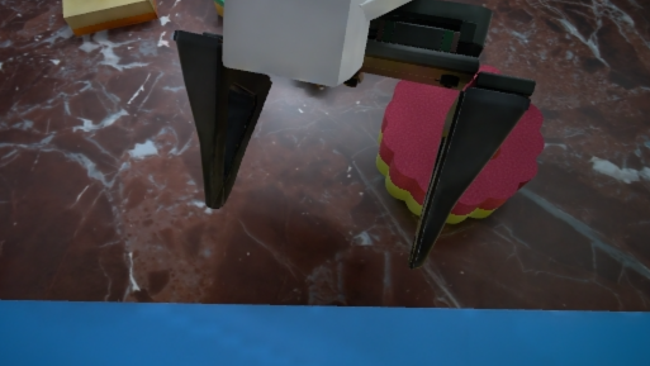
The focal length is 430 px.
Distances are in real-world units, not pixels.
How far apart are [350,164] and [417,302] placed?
0.104 metres

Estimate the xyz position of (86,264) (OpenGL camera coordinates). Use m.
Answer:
(-0.159, -0.054, -0.277)

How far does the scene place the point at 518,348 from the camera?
12.8 cm

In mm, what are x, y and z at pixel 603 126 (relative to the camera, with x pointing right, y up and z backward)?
(203, 42, -325)

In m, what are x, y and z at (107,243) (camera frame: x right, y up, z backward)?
(-0.148, -0.041, -0.283)

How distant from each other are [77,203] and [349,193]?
19.1 centimetres

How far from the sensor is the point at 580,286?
27.9 centimetres

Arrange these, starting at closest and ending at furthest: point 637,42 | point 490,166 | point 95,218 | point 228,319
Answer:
point 228,319
point 490,166
point 95,218
point 637,42

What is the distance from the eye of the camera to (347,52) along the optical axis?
0.099 m

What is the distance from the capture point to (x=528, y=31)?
0.359 m

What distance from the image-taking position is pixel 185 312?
129mm

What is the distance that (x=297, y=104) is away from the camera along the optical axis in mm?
328

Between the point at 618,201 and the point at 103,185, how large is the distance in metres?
0.358

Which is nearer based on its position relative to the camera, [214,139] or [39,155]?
[214,139]

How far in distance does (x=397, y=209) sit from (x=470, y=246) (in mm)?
53

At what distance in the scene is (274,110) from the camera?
326 mm

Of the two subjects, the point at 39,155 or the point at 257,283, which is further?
the point at 39,155

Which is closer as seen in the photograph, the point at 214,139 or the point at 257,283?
the point at 214,139

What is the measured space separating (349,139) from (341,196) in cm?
4.5

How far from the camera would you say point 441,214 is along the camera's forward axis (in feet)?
0.569

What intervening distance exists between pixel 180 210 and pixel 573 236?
264mm

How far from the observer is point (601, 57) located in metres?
0.349

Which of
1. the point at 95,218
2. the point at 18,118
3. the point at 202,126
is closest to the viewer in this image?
the point at 202,126
